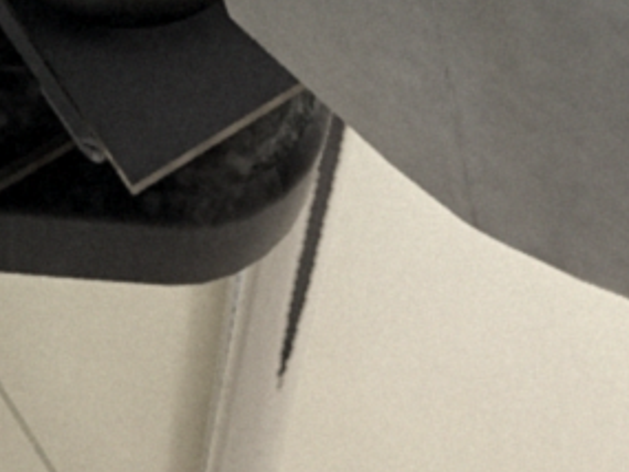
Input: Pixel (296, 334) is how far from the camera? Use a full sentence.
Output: The range from the camera to pixel (296, 334) is 0.898 m.
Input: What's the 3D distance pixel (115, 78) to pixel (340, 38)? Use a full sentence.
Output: Pixel (340, 38) lies at a distance from pixel (115, 78) of about 0.151 m.
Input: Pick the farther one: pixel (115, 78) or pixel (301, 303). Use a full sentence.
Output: For pixel (115, 78) versus pixel (301, 303), the deeper object is pixel (301, 303).
